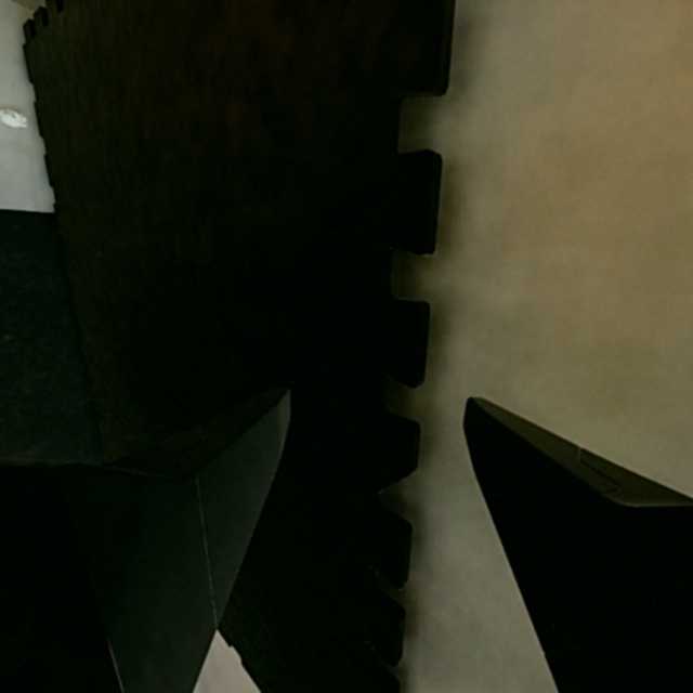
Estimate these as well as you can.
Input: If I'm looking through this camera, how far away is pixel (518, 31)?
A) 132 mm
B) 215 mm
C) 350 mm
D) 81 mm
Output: A
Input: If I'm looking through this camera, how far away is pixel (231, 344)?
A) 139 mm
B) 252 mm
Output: B
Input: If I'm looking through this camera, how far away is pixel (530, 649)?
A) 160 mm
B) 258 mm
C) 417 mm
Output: A
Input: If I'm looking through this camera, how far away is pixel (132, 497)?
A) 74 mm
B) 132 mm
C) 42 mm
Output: C
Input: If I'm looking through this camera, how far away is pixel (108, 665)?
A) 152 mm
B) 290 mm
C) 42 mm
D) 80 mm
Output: C
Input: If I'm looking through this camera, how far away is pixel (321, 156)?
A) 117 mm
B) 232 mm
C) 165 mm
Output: C
